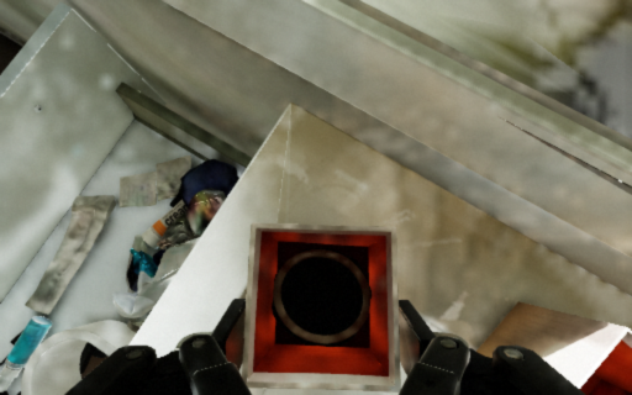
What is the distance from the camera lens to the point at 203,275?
0.843ft

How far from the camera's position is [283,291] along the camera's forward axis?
0.637 ft

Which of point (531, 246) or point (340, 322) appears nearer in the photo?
point (340, 322)

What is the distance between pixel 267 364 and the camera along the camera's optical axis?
16.8 cm

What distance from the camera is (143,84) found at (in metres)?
0.541

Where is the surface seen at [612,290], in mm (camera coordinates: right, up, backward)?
(213, -67, -250)

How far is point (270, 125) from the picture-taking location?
38.3 centimetres

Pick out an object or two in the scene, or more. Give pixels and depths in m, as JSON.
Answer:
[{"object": "long flat strip", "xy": [72, 245], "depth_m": 0.509}, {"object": "beige-grey sachet", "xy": [164, 174], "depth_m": 0.540}, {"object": "dark ring", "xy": [358, 326], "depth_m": 0.186}, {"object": "small teal spray bottle", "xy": [33, 327], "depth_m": 0.481}]

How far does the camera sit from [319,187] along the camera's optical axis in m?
0.267

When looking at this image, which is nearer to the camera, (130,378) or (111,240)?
(130,378)

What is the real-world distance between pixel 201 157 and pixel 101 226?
0.575 ft

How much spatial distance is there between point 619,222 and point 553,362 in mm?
77

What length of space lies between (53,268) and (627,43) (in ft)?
2.116

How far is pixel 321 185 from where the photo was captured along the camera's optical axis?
267 mm

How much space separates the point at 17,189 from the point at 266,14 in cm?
44.7

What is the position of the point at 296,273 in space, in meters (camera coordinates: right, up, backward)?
(-0.011, -0.043, -0.196)

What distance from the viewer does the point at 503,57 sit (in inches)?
5.73

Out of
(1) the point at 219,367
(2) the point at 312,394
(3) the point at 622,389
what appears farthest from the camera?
(2) the point at 312,394
